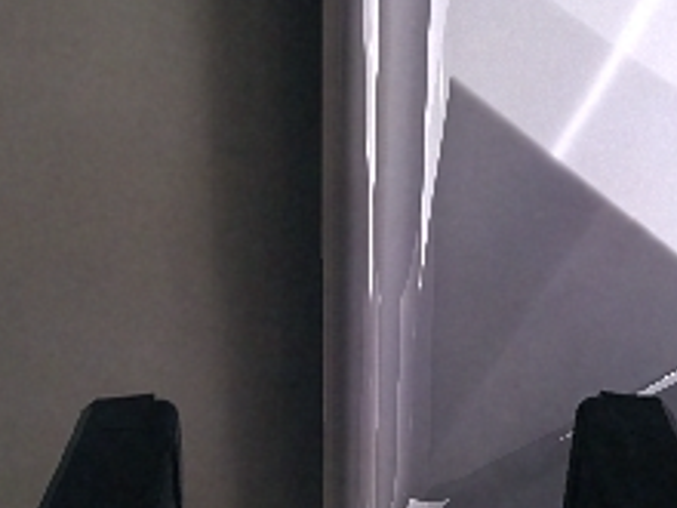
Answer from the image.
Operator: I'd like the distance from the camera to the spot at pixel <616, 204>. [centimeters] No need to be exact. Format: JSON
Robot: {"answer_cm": 26}
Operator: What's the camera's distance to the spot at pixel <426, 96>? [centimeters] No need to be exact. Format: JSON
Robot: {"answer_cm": 22}
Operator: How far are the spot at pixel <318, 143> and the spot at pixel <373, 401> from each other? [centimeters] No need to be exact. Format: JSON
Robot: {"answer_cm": 4}
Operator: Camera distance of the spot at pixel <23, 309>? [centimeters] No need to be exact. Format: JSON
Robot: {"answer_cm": 20}
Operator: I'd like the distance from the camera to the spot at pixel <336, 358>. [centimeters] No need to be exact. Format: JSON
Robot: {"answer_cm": 23}
